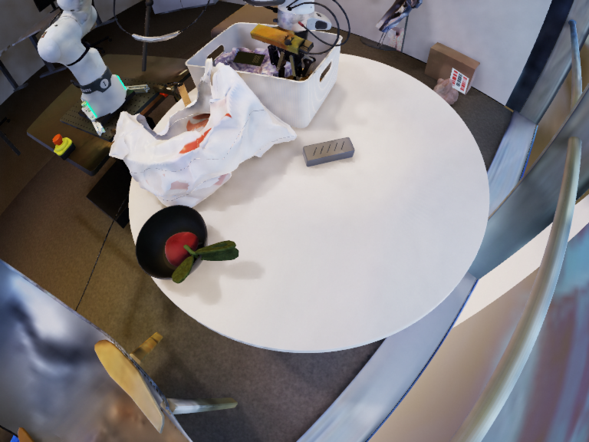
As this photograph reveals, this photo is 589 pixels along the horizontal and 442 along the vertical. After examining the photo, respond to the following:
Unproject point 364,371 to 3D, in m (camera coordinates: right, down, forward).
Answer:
(0.294, 0.631, 1.131)

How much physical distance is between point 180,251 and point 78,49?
0.70 meters

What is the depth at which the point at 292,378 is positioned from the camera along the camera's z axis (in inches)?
45.57

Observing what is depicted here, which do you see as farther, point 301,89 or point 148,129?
point 148,129

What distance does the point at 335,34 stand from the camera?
30.44 inches

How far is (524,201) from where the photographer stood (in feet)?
2.61

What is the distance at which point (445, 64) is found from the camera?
186.2 centimetres

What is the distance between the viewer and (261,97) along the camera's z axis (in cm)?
74.6

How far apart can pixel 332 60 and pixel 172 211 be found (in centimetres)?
58.5

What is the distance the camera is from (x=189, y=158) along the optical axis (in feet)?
1.93

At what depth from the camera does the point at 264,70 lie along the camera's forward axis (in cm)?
80.1

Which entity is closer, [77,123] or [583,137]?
[583,137]

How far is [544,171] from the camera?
67.2cm

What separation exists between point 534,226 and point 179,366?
1.55 metres

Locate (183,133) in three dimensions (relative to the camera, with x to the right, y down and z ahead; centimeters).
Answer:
(-23.4, -18.4, 59.0)

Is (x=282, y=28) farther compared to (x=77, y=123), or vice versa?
(x=77, y=123)

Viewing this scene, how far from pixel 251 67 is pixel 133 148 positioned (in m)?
0.47

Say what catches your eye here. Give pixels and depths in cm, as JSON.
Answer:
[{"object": "stop switch", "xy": [60, 143], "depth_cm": 81.0}, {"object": "carton", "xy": [443, 68], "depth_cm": 190.2}, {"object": "dark grey block", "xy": [320, 153], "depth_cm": 71.9}, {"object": "white carrier bag", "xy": [229, 129], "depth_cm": 59.5}]
